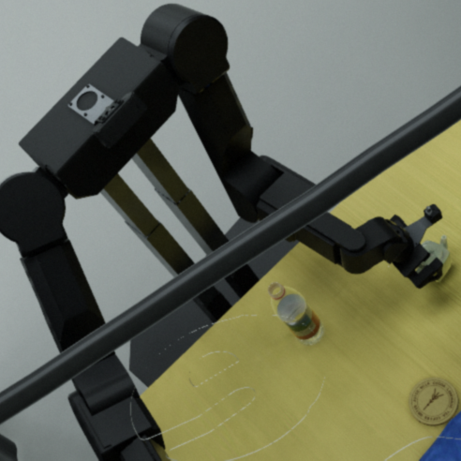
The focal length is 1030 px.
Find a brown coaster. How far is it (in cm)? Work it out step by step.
Location: (428, 393)
Endpoints: (416, 419), (451, 384)
Size in the image = √((451 − 416)² + (419 − 384)²) = 49 px
True size ≈ 9.5 cm
Depth = focal length × true size ÷ size in the image = 1030 × 9.5 ÷ 49 = 199.7 cm
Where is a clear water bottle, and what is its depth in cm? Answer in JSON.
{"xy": [302, 312], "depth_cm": 201.5}
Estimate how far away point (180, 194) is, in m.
2.15
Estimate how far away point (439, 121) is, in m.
0.79
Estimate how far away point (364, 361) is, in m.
2.07
